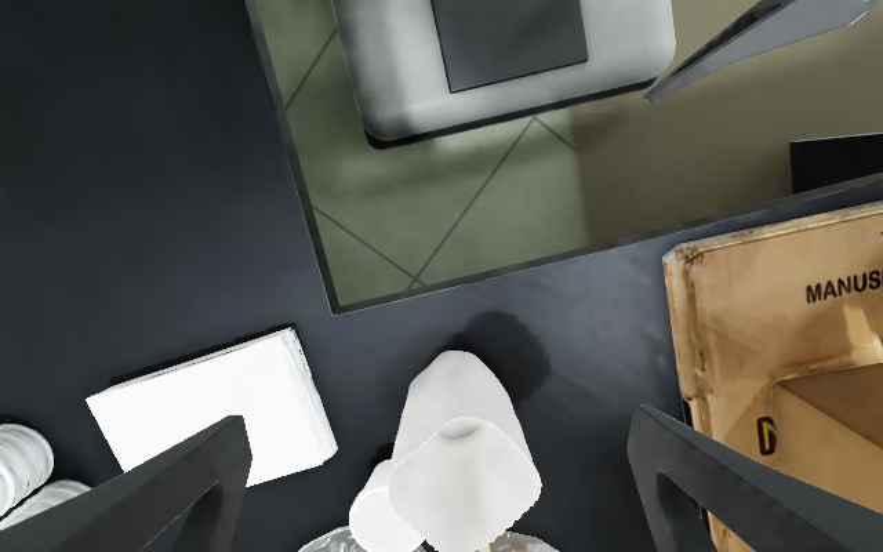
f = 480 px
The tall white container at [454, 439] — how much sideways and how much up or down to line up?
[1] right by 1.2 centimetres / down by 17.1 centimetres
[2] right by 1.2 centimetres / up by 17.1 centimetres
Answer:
1
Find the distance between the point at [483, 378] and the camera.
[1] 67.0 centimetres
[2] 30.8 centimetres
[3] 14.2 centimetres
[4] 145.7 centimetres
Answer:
2
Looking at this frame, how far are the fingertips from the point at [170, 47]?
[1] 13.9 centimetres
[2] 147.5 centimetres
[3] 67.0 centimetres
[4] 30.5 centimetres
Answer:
4
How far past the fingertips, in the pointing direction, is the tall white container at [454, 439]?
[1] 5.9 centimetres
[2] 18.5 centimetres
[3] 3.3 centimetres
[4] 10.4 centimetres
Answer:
2
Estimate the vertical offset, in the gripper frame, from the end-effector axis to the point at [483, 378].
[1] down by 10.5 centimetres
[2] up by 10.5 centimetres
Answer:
1
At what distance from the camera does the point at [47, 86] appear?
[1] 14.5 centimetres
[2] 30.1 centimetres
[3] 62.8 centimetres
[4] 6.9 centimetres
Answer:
2
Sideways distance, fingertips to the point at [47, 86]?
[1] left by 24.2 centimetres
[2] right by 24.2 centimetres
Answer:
1
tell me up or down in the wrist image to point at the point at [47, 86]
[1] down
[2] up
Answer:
2
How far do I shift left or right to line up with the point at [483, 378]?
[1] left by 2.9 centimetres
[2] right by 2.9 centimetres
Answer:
2
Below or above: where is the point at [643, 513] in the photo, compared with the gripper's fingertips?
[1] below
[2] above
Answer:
1
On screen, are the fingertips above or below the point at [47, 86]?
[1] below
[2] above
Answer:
1
